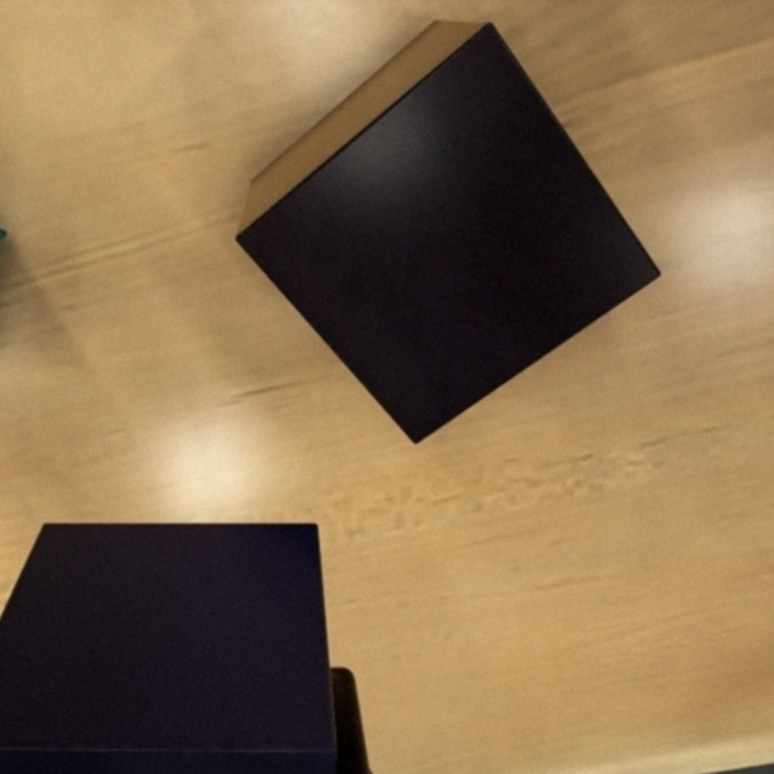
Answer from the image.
Could a parallel gripper set to 4 in close around the black cube at (474,251)?
A) Yes B) No
A)
